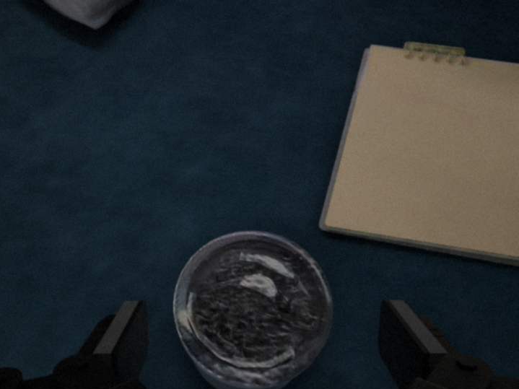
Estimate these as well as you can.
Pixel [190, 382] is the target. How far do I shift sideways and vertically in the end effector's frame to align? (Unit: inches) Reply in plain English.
Move 1.2 inches left and 1.4 inches down.
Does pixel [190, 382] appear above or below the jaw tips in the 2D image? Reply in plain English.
In the 2D image, pixel [190, 382] is below the jaw tips.
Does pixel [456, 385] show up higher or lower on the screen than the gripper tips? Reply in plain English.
In the image, pixel [456, 385] appears lower than the gripper tips.
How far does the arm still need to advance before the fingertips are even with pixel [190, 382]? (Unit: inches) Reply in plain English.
Around 0.4 inches forward.
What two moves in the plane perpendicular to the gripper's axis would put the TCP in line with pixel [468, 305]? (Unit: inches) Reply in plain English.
Move the gripper 3.9 inches right and 0.5 inches down.
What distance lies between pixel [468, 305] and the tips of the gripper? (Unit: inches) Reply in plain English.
Distance is 4.2 inches.
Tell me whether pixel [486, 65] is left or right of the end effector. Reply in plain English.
Going by the photo, right.
